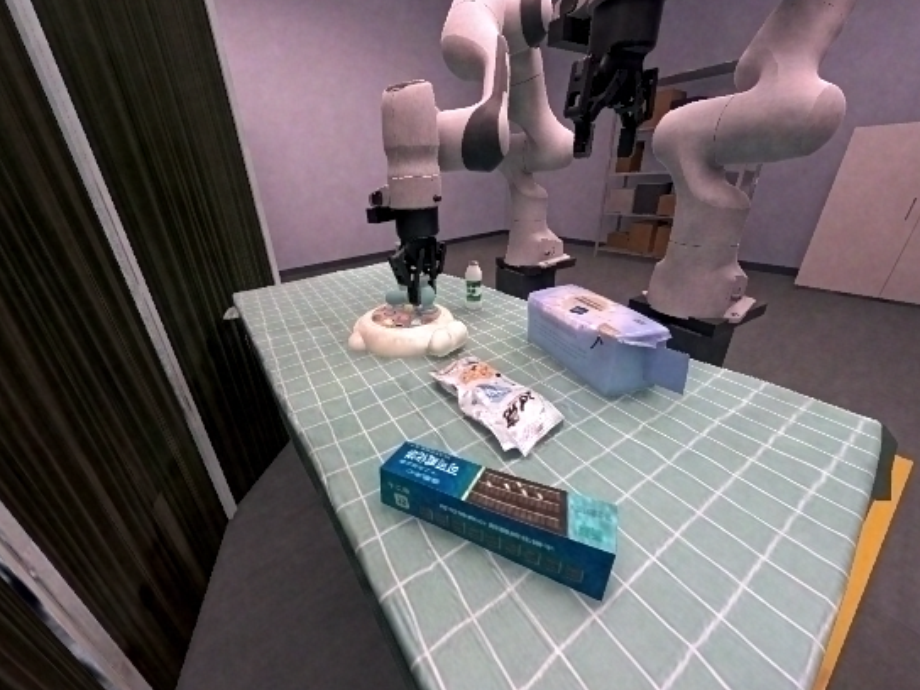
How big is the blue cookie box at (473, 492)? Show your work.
True size ≈ 20.1 cm
Endpoints: (390, 455), (615, 556)
Size in pixels = √((615 - 390)² + (556 - 455)²) = 247 px
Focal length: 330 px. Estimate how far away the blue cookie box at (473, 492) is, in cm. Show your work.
Distance from the camera = focal length · true size / size in pixels = 330 · 20.1 / 247 = 26.9 cm
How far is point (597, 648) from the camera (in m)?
0.227
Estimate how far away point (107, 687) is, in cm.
55.5
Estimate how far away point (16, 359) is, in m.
0.509
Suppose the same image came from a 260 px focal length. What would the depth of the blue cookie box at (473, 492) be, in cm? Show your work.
Distance from the camera = focal length · true size / size in pixels = 260 · 20.1 / 247 = 21.2 cm
